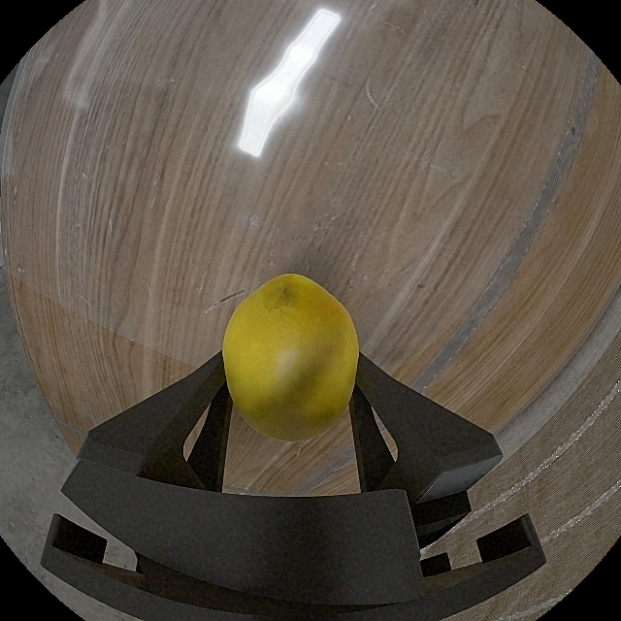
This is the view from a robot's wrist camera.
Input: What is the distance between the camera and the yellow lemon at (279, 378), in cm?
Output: 8.0cm
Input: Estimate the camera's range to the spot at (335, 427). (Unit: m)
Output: 0.275m
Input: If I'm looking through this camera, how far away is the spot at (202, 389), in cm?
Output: 7.3cm
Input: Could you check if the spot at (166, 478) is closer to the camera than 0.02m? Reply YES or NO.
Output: NO
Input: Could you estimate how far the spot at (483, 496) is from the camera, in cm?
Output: 30.4cm
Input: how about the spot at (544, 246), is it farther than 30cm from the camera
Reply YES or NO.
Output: NO
